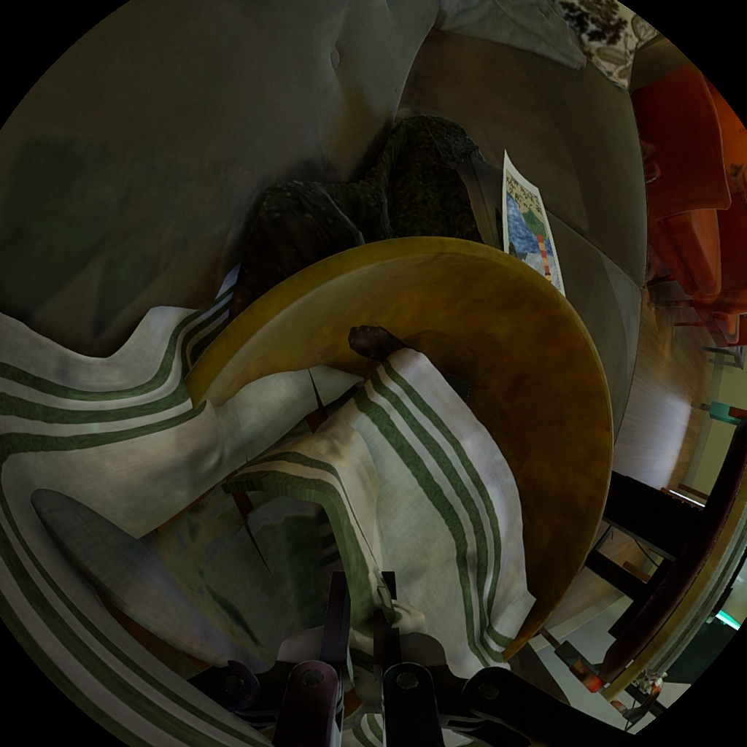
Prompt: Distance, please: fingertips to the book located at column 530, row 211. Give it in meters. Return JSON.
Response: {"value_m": 0.321}

